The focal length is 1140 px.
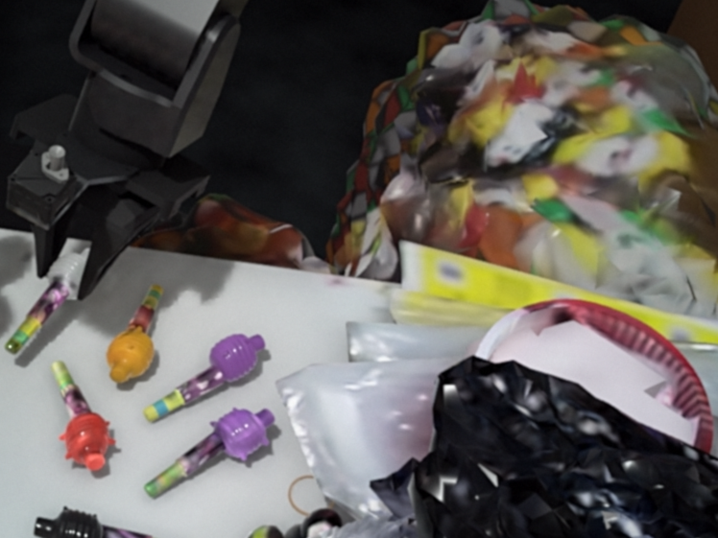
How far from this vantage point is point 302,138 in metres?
2.02

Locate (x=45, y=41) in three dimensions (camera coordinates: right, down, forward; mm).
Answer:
(-562, -407, 2061)

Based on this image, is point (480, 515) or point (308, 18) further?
point (308, 18)

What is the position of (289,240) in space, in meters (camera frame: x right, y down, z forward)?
(-0.063, -0.026, 1.029)

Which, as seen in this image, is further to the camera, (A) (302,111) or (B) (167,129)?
(A) (302,111)

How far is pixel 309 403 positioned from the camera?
0.66 m

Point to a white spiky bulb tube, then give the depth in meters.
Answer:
[70,267], 0.698 meters

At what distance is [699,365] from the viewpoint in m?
0.77

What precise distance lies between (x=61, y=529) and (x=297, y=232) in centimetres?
48.8

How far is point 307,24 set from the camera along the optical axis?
225.2cm

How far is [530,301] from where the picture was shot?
31.96 inches

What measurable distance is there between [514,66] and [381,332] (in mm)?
448

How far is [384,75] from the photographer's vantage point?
219.1 cm

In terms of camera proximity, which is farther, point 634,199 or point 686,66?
point 686,66

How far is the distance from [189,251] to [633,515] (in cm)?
58.3

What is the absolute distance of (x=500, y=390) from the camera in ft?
1.70

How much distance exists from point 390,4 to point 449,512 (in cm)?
197.3

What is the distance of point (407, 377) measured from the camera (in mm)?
687
